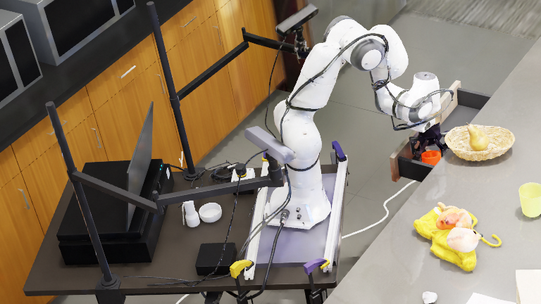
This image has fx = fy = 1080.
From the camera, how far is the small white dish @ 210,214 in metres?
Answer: 3.67 metres
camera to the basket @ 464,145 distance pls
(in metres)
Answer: 3.61 metres
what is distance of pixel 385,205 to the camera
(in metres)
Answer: 4.85 metres
